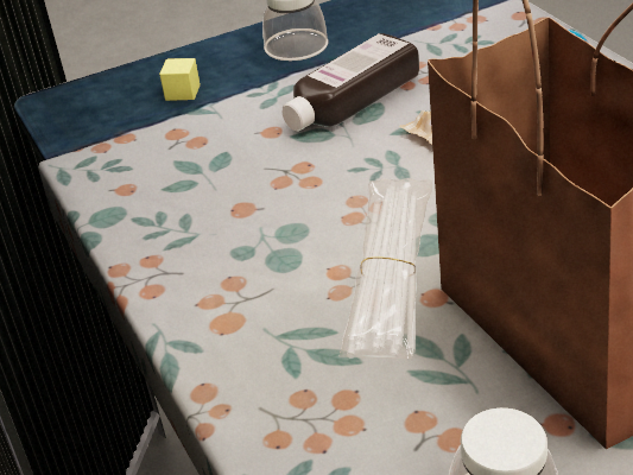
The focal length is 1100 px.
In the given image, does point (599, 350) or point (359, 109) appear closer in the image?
point (599, 350)

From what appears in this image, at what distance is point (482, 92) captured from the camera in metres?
0.82

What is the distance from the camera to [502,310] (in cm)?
83.6

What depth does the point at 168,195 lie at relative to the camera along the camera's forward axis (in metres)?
1.08

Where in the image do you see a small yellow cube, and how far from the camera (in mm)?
(183, 80), 1206 mm

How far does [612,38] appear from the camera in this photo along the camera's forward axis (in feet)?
8.85

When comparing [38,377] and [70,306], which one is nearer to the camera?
[38,377]

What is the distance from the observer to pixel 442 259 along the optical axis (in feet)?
2.95

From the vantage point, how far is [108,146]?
1.16 meters

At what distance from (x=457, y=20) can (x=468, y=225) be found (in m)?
0.54

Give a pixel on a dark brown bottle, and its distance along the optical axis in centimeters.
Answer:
(388, 67), 116.0 centimeters

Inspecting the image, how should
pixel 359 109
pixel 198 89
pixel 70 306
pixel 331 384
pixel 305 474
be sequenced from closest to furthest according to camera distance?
pixel 305 474
pixel 331 384
pixel 359 109
pixel 198 89
pixel 70 306

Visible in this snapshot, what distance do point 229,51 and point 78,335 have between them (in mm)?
455

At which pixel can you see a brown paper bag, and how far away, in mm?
(536, 216), 723 mm

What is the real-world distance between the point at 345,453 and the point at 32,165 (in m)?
0.71

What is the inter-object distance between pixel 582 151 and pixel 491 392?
0.20 meters

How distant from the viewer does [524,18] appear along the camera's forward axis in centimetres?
129.4

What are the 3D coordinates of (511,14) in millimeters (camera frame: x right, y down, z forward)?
(230, -263, 1304)

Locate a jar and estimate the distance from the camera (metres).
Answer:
(291, 36), 1.247 metres

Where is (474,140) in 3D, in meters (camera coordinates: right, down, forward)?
(0.110, -0.067, 0.766)

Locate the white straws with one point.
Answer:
(369, 325)

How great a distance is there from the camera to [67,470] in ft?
4.80
